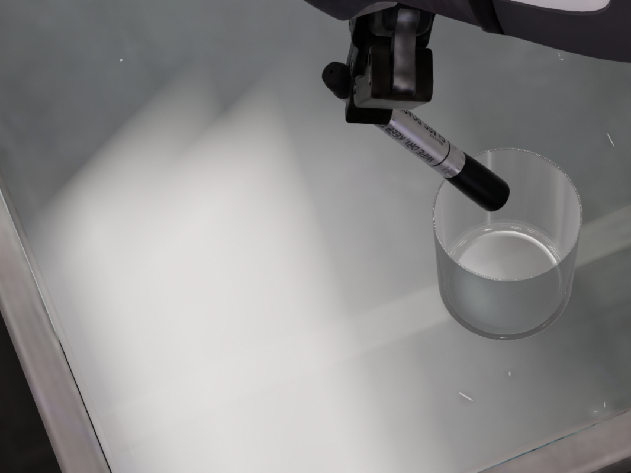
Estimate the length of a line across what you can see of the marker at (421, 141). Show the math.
Actual size ≈ 1.6 cm
Opposite edges: (412, 153), (432, 127)
Size in the image = √((432 − 412)² + (153 − 127)²) = 33 px
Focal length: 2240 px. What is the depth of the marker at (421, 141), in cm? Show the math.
Depth = focal length × actual size ÷ size in the image = 2240 × 1.6 ÷ 33 = 108.6 cm
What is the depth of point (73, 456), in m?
1.262
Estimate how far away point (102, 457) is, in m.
1.261
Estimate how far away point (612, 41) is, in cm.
63.2
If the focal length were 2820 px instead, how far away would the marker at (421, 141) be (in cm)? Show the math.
Depth = focal length × actual size ÷ size in the image = 2820 × 1.6 ÷ 33 = 136.7 cm
